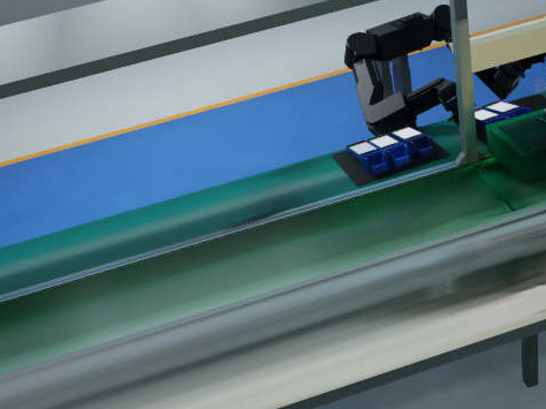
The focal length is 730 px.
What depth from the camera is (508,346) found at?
2639 mm

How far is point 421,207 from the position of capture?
2.262 metres

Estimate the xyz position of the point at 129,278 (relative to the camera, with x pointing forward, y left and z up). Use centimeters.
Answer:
(225.8, 44.1, -22.7)

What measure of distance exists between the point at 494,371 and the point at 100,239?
57.12 inches

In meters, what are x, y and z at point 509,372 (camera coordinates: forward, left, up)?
(2.533, -0.834, -0.593)

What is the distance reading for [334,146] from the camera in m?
4.211

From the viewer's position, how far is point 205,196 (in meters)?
2.588

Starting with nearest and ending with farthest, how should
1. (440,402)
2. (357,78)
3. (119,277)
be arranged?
(119,277), (440,402), (357,78)

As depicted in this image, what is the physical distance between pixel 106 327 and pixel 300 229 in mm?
655

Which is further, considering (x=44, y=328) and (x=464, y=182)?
(x=464, y=182)

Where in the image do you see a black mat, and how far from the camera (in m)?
[348, 165], 2.566 m

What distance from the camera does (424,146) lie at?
253.9cm

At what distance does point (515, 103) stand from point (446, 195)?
0.661 m

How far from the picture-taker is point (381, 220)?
88.44 inches

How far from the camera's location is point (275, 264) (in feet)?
7.103

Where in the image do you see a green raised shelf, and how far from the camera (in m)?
[517,138], 2.291 m

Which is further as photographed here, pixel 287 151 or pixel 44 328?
pixel 287 151

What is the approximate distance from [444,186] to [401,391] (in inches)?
30.03

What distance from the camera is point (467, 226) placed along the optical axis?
2132 millimetres
